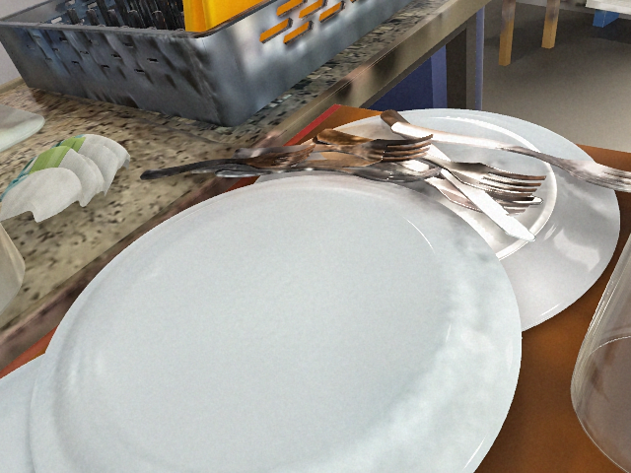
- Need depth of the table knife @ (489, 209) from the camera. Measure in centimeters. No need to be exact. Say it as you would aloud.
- thirty-one centimetres
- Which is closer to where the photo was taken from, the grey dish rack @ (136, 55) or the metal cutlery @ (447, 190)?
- the metal cutlery
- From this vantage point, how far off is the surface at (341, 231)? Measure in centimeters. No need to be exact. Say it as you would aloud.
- thirty-one centimetres
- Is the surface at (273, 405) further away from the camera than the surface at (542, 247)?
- no
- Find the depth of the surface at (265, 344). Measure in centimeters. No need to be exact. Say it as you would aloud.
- twenty-five centimetres
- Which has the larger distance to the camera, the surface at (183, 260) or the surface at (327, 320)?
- the surface at (183, 260)
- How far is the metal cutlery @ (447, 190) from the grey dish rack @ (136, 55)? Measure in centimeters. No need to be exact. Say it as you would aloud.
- forty centimetres
